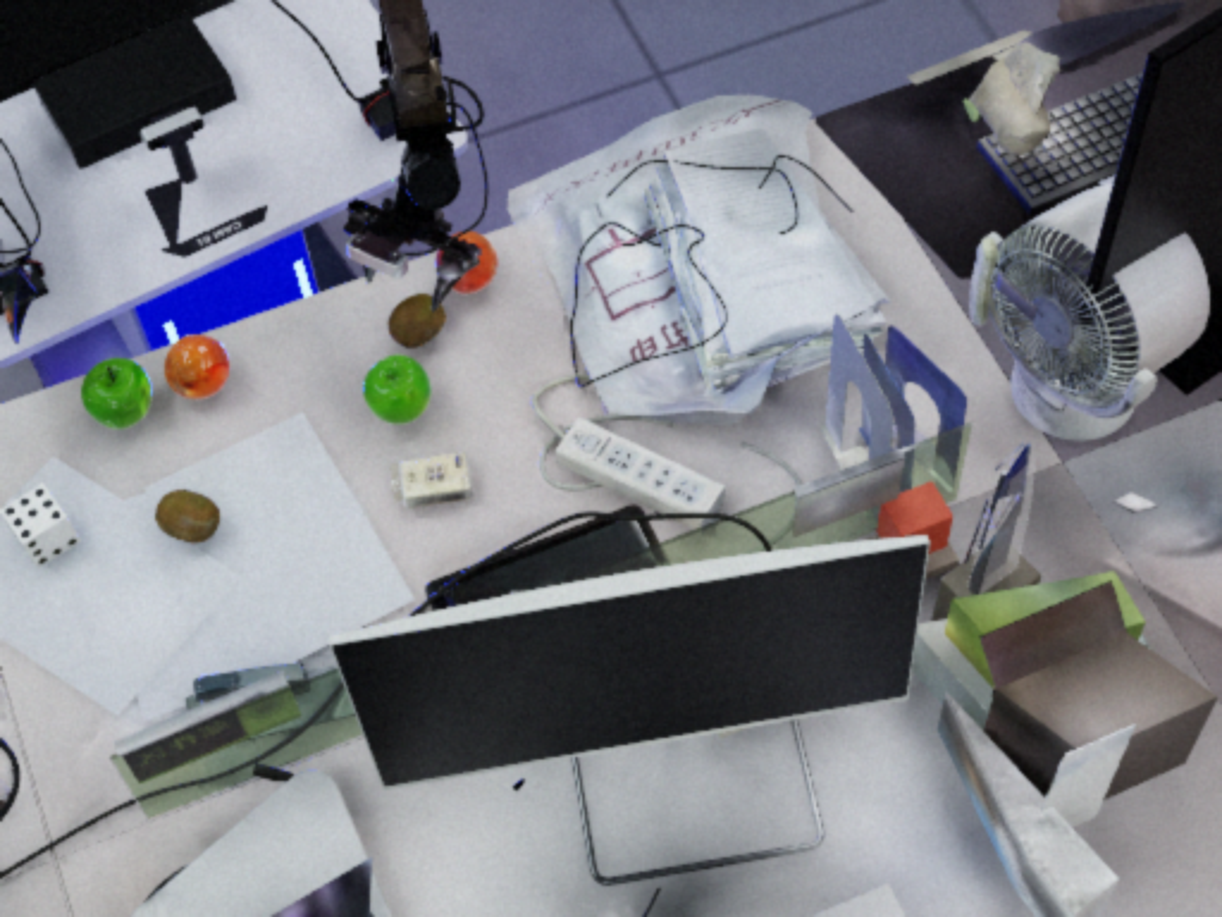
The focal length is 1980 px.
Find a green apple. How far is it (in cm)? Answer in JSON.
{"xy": [395, 397], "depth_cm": 231.1}
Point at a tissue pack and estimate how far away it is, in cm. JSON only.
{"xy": [416, 483], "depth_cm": 229.2}
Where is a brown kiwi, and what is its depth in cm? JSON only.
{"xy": [201, 512], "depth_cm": 225.3}
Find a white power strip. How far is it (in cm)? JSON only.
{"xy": [597, 464], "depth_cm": 228.9}
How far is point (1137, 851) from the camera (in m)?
2.052
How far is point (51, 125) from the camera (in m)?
2.657
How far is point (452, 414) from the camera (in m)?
2.377
